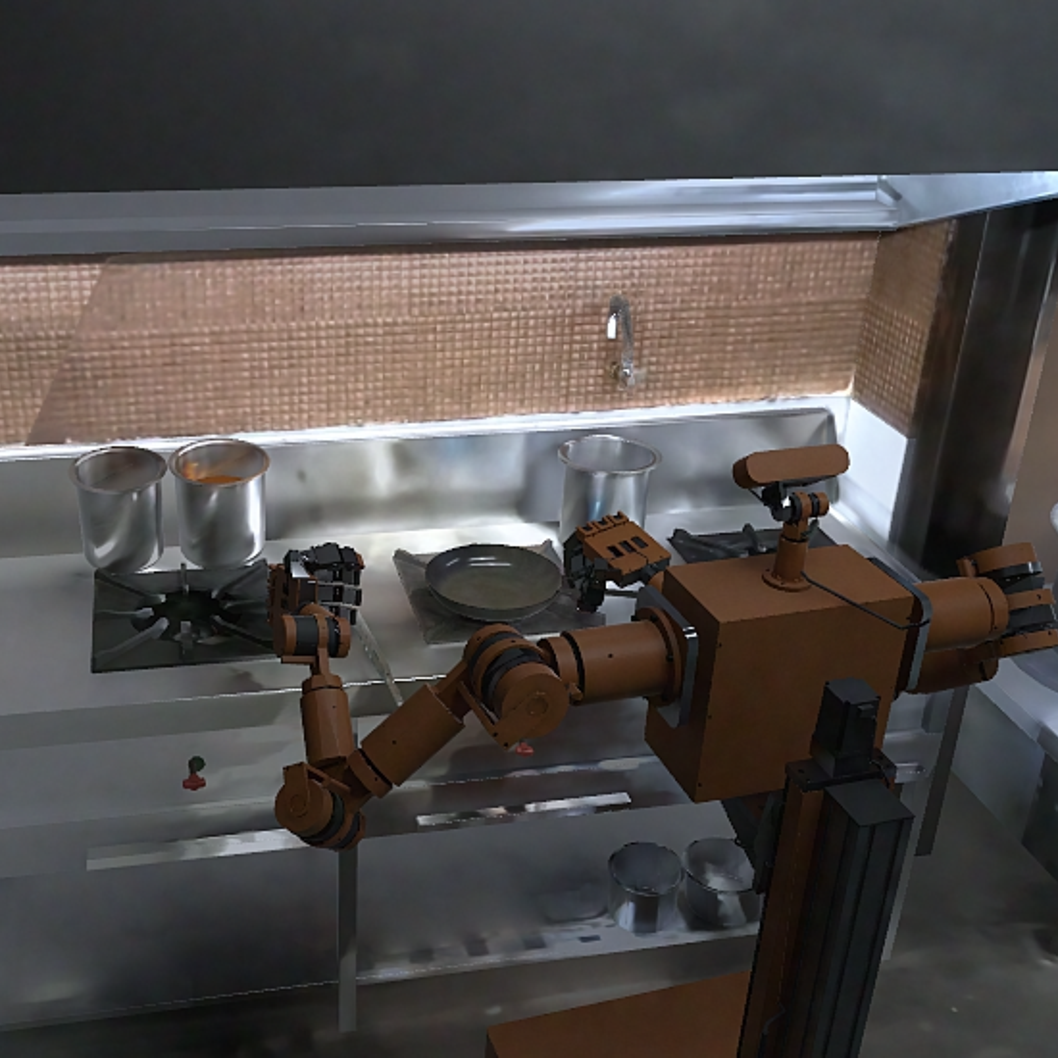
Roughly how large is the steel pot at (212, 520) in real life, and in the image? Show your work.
Real size ≈ 28.6 cm
Edge pixels: (219, 438), (219, 568)
Size in pixels = 568 − 438 = 130 px
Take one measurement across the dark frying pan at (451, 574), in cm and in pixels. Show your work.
Real size ≈ 27.8 cm
Edge pixels: (427, 582), (563, 582)
Size in pixels = 563 − 427 = 136 px
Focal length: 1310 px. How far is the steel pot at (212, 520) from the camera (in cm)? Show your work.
Distance = focal length × real size / size in pixels = 1310 × 28.6 / 130 = 288.2 cm
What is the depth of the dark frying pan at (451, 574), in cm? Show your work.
Distance = focal length × real size / size in pixels = 1310 × 27.8 / 136 = 267.8 cm
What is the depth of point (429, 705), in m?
1.777
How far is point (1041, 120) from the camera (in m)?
2.047
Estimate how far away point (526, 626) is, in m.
2.622
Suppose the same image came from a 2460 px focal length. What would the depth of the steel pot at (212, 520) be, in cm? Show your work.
Distance = focal length × real size / size in pixels = 2460 × 28.6 / 130 = 541.2 cm
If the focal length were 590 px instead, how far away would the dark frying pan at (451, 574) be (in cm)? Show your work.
Distance = focal length × real size / size in pixels = 590 × 27.8 / 136 = 120.6 cm
